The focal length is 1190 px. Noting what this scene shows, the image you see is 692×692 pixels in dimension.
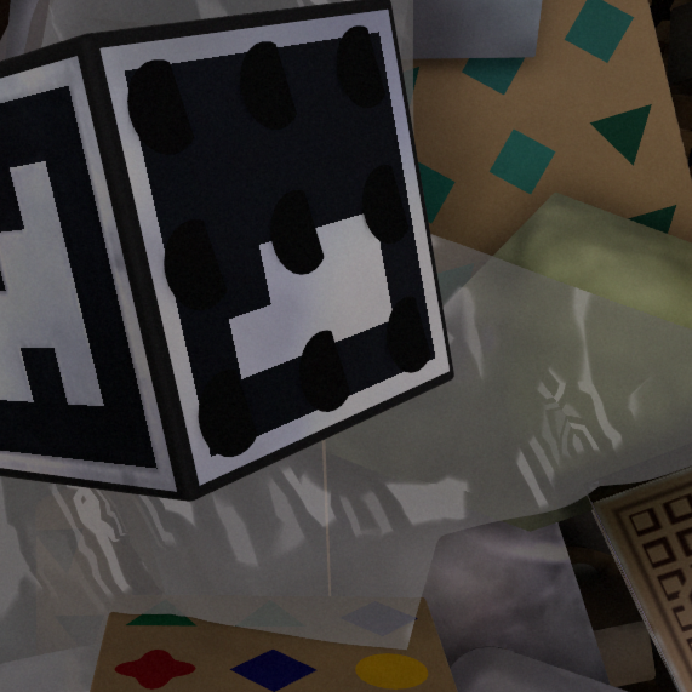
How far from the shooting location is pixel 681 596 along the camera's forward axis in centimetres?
20.1

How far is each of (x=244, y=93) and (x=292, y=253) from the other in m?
0.021

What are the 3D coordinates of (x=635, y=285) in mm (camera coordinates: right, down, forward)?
(48, -10, 202)

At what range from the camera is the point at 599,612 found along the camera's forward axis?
277 millimetres

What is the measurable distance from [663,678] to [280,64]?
20.0cm

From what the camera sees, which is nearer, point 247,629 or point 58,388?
point 58,388

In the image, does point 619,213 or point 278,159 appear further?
point 619,213

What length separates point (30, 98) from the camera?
0.461ft

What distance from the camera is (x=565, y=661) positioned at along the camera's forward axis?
0.231m

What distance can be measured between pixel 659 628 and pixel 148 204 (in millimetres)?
119

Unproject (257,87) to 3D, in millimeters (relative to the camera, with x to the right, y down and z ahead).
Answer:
(-11, -32, 150)

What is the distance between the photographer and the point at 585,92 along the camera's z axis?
0.721 feet

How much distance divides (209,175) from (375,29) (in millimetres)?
37

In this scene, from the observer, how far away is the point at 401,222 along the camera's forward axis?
170mm

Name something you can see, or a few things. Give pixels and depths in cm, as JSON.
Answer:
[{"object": "marker cube", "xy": [78, 179], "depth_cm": 13.9}]

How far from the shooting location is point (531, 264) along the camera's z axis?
0.676 feet

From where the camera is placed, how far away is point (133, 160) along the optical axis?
0.137 meters

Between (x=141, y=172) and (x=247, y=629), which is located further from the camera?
(x=247, y=629)
